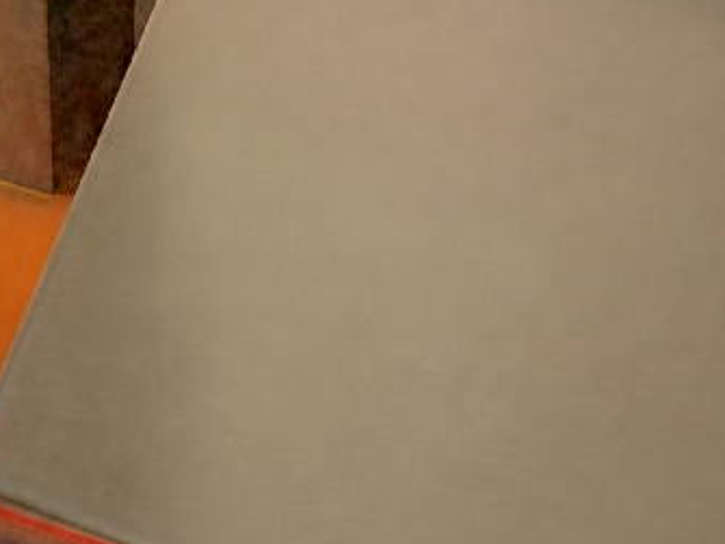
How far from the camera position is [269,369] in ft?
1.27

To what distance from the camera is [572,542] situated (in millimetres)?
374

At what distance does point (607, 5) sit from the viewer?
1.269ft

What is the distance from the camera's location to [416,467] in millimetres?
380

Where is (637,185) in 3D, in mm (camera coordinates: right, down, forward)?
(57, -18, 381)

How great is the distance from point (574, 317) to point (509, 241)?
21mm

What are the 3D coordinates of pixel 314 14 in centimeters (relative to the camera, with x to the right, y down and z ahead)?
(-1.0, -5.6, 39.5)

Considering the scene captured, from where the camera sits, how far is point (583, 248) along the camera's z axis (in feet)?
1.25

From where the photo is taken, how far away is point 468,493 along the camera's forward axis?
37.8 centimetres

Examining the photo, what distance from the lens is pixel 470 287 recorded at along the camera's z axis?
38.3 centimetres

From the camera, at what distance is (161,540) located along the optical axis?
1.265 ft

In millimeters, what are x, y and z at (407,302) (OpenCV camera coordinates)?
(9, 6, 385)

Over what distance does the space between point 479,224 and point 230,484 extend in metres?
0.08

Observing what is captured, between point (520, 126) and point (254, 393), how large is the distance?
3.13 inches

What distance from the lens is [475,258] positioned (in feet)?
1.26
